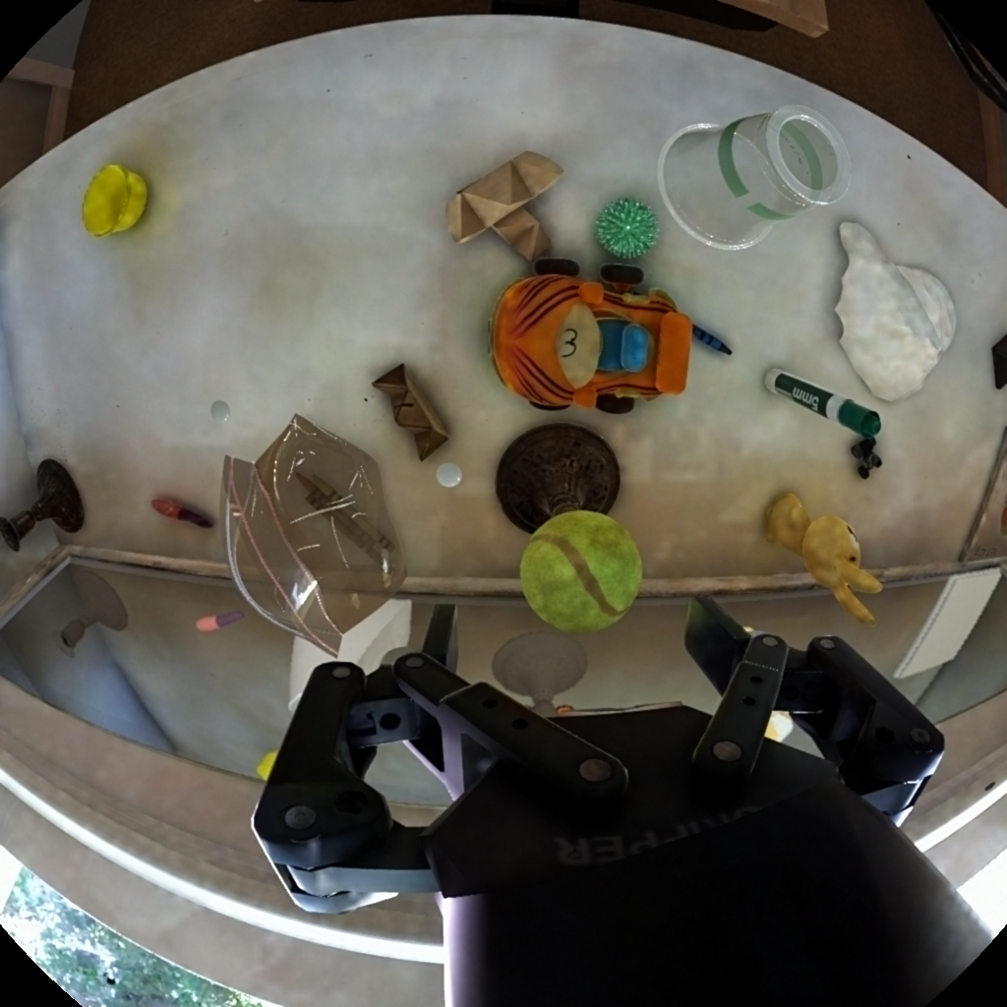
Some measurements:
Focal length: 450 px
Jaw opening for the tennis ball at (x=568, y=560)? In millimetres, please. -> 59 millimeters
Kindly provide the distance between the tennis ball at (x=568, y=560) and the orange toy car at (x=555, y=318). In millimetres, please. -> 128 millimeters
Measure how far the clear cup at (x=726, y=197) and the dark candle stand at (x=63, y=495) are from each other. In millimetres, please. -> 645 millimeters
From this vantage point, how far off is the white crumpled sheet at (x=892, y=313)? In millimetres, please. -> 215 millimeters
